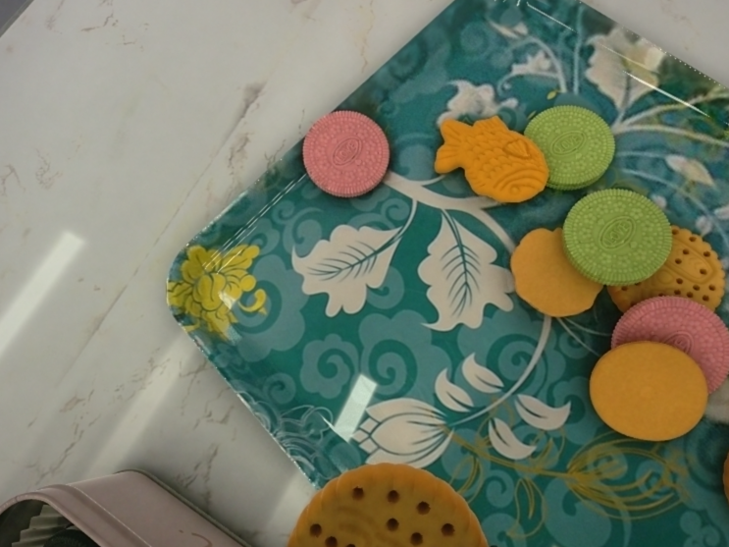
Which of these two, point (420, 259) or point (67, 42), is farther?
point (67, 42)

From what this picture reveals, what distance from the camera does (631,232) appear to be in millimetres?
201

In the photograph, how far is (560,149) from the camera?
229mm

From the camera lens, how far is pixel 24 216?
0.29 m

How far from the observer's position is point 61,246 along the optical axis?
28.2 centimetres

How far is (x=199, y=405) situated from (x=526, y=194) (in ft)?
0.62

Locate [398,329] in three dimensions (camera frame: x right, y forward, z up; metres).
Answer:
(0.017, 0.228, -0.027)

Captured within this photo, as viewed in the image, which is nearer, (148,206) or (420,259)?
(420,259)

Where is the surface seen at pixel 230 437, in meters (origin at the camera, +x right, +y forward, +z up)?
(-0.064, 0.234, -0.079)

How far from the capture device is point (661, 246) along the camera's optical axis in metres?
0.20

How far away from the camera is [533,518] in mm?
196

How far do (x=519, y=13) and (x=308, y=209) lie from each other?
0.17m

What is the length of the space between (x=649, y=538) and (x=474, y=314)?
0.370 feet

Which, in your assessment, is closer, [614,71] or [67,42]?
[614,71]

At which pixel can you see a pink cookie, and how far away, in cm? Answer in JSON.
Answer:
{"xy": [333, 153], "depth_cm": 24.4}

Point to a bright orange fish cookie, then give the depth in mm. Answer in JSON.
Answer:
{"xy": [515, 157], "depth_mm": 222}

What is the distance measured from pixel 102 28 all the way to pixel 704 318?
0.39 metres

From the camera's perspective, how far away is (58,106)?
1.027 ft

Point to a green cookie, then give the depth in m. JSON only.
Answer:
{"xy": [587, 148], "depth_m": 0.227}

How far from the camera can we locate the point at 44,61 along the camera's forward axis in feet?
1.07
